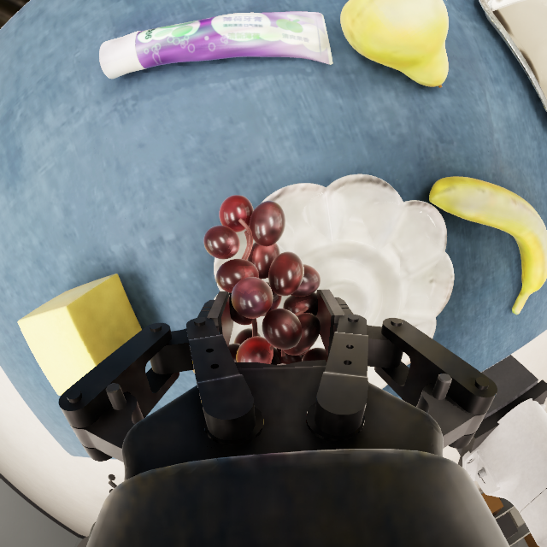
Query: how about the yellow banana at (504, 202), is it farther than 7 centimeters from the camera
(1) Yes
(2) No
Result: 1
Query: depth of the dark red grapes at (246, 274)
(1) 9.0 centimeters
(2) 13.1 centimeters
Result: 2
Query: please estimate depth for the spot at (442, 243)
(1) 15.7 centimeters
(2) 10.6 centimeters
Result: 1
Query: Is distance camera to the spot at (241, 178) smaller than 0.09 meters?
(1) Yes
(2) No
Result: 2
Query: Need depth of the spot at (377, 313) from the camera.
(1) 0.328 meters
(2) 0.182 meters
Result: 2
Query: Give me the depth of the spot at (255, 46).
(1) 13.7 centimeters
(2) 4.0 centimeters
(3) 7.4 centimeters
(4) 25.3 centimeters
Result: 1
